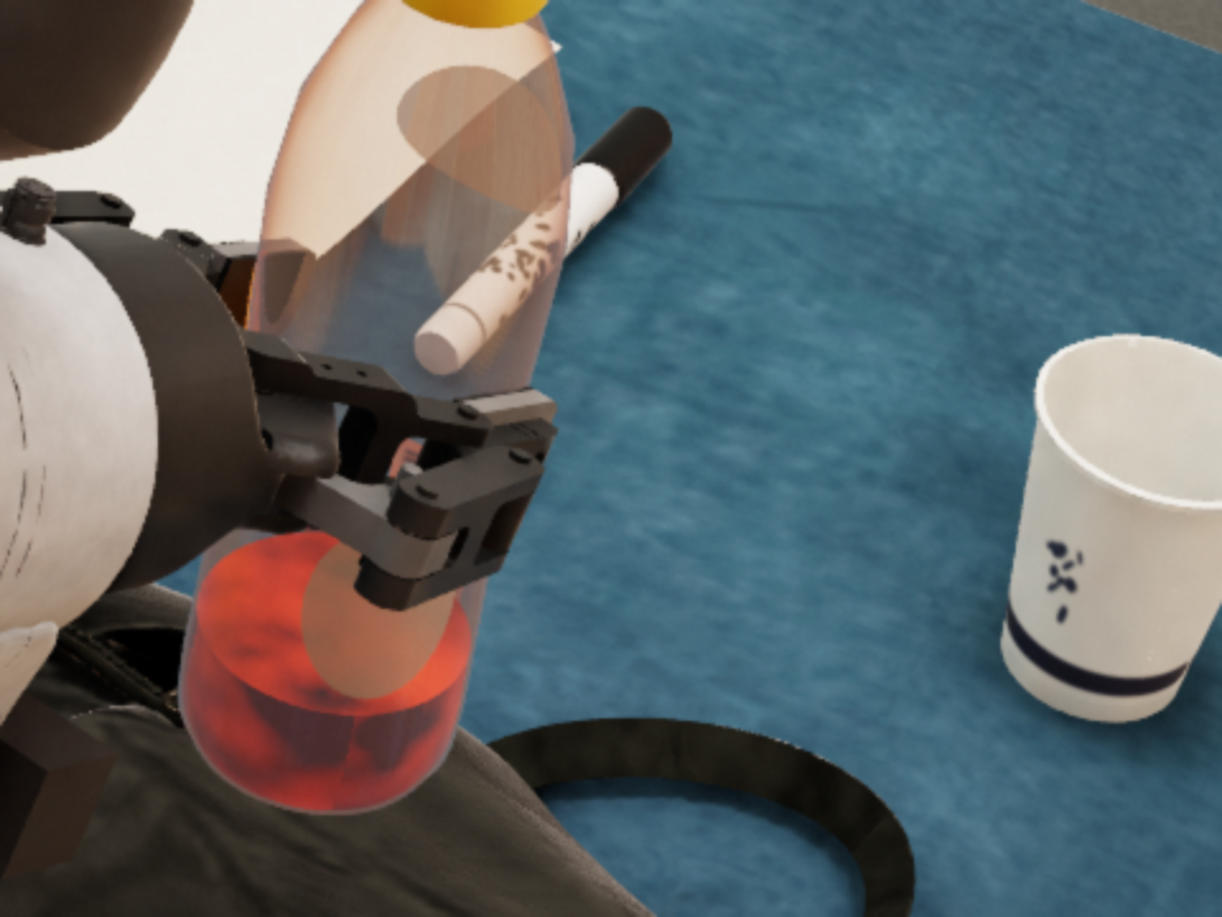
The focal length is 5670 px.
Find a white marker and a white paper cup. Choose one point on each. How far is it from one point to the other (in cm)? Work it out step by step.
White marker: pixel (625, 164), depth ≈ 172.5 cm
White paper cup: pixel (1111, 462), depth ≈ 160.6 cm
Difference in the image plane ≈ 16.5 cm
Depth difference = 172.5 - 160.6 = 11.9 cm
Distance = √(difference in the image plane² + depth difference²) = √(16.5² + 11.9²) = 20.3 cm
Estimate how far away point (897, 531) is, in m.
1.64
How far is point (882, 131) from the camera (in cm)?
179.5
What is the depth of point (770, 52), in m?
1.82
